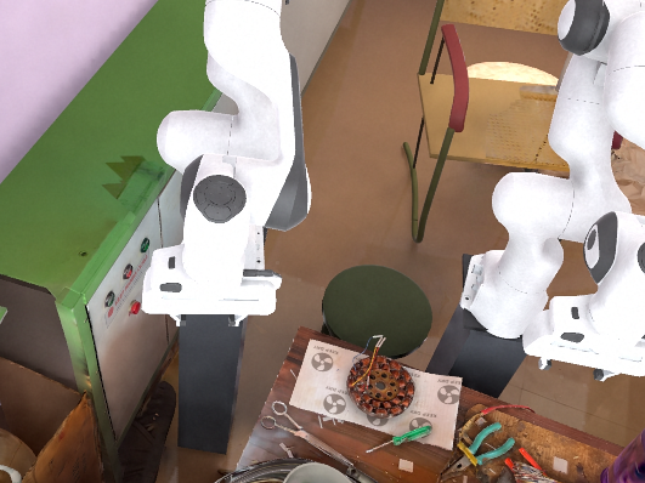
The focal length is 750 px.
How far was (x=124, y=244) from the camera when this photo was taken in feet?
5.06

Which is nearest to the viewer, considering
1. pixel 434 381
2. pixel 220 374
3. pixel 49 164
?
pixel 434 381

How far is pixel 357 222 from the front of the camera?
111.35 inches

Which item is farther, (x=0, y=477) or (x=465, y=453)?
(x=0, y=477)

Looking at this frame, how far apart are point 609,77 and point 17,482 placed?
4.045 ft

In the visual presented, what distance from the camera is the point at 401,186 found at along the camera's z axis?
299.3cm

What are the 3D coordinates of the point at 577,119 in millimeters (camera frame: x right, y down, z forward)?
(446, -214, 1309)

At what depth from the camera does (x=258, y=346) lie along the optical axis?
241.1cm

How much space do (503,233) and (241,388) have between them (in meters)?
1.23

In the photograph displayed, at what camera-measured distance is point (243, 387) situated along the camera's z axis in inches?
90.87

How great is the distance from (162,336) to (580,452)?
1.11 meters

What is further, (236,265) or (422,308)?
(422,308)

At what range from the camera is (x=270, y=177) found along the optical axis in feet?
3.47

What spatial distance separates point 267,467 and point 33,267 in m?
0.59

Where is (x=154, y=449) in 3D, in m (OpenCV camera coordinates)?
(-0.468, 0.582, 2.105)

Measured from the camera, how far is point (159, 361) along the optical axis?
207.2 centimetres

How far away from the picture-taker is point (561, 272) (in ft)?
9.26
